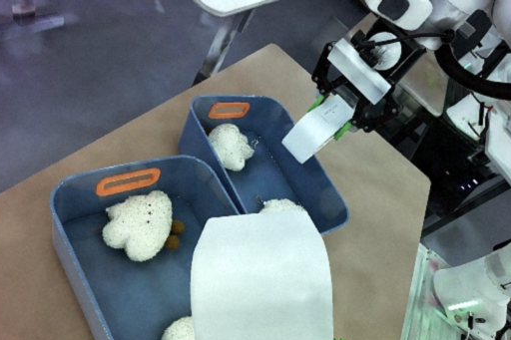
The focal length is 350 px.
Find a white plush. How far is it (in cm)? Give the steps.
Position in the image: (136, 234)
Opposite edges: (107, 245), (172, 212)
Span in pixels = √((172 - 107)² + (245 - 212)²) = 73 px
True span ≈ 9.0 cm
Distance from the camera = focal length · true span / span in pixels = 350 · 9.0 / 73 = 43.2 cm
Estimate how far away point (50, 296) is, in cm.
39.2
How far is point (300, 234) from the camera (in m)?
0.127
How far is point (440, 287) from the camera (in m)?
0.938
